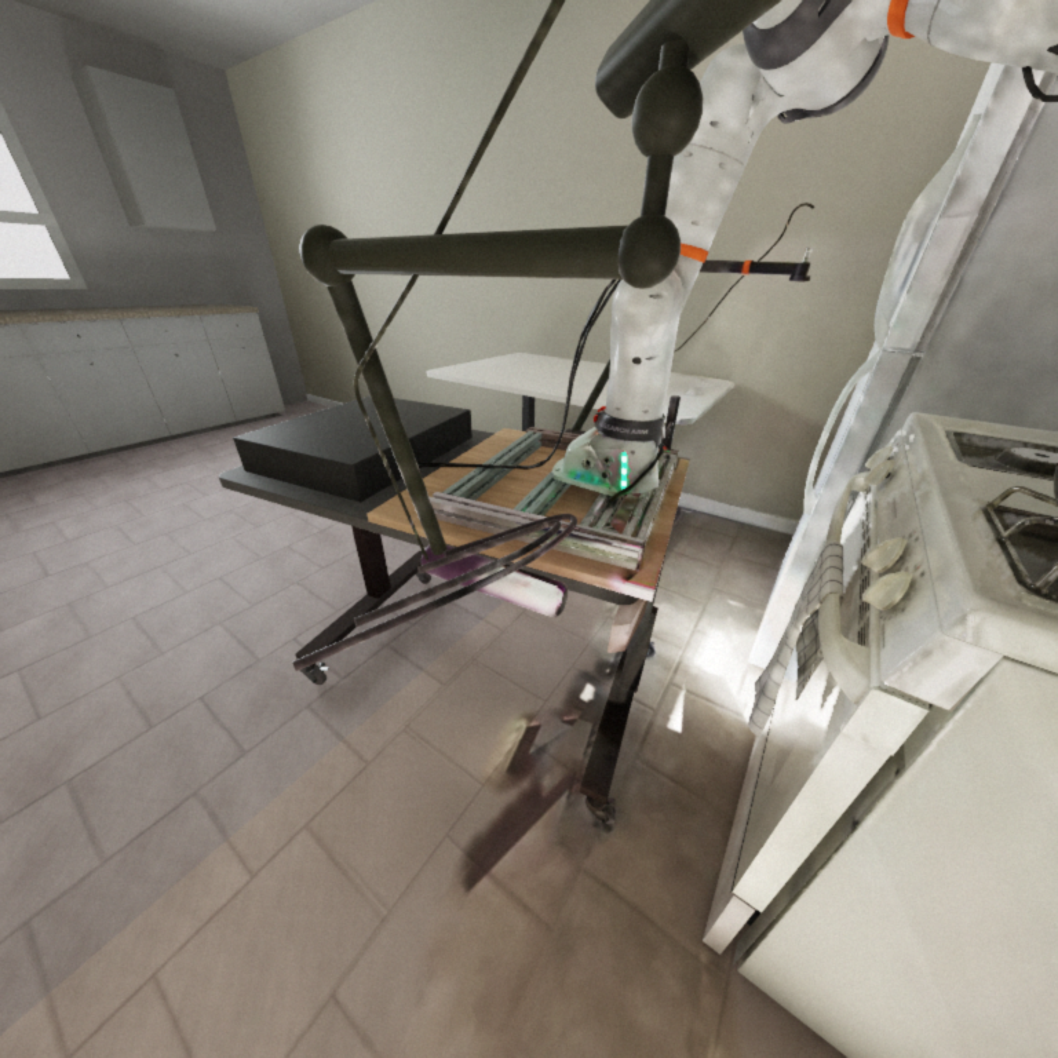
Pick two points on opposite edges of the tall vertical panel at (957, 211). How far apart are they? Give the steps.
True size ≈ 12.7 cm
Edges: (920, 193), (984, 224)
Size in the image = √((984 - 920)² + (224 - 193)²) = 71 px
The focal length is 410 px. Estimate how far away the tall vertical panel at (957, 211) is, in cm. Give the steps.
Depth = focal length × true size / size in the image = 410 × 12.7 / 71 = 73.3 cm
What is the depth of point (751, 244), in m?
1.813
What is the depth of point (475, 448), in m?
1.164
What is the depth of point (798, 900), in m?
0.617
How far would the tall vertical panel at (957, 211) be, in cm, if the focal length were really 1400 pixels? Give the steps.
Depth = focal length × true size / size in the image = 1400 × 12.7 / 71 = 250.4 cm
